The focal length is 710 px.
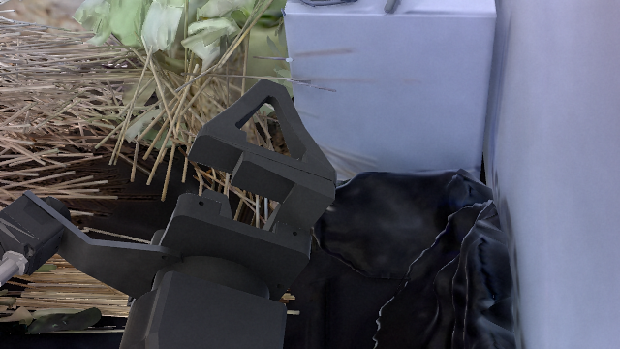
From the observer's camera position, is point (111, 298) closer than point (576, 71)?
No

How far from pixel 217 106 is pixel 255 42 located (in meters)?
0.095

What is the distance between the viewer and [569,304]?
15.29 inches

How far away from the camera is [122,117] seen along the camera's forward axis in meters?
0.823

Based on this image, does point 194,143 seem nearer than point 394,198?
Yes

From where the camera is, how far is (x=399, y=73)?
66.2cm

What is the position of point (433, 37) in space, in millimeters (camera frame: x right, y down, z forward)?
(110, -122, 630)

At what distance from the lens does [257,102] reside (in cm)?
35.8

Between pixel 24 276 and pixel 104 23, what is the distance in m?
0.281

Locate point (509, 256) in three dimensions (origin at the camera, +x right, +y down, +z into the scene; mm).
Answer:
(164, 68, 585)

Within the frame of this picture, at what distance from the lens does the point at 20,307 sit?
66.0 centimetres

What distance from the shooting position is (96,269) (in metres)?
0.338

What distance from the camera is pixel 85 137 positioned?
0.835 metres

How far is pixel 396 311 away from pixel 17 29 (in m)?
0.501

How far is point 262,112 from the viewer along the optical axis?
0.779 meters

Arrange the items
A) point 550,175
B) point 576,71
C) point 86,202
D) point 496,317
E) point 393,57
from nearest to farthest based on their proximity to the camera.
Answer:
point 576,71
point 550,175
point 496,317
point 393,57
point 86,202

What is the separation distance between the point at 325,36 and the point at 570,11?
0.952ft
